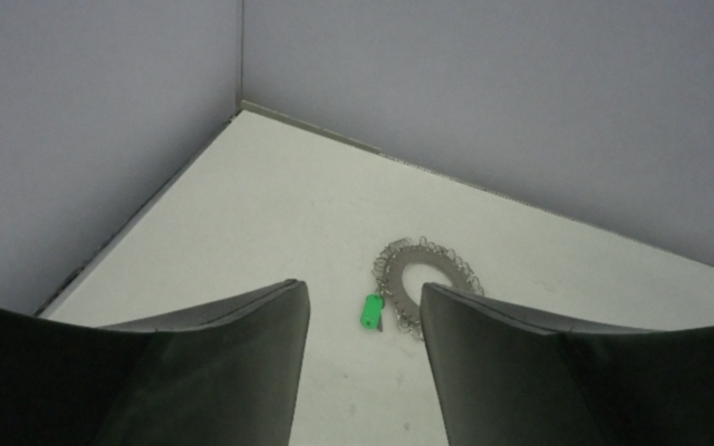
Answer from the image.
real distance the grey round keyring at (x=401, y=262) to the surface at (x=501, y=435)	0.42 metres
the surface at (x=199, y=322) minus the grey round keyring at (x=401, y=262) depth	-0.43 metres
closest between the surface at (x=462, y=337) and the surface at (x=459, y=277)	the surface at (x=462, y=337)
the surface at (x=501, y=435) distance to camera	0.05 metres
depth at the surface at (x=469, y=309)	0.07 metres
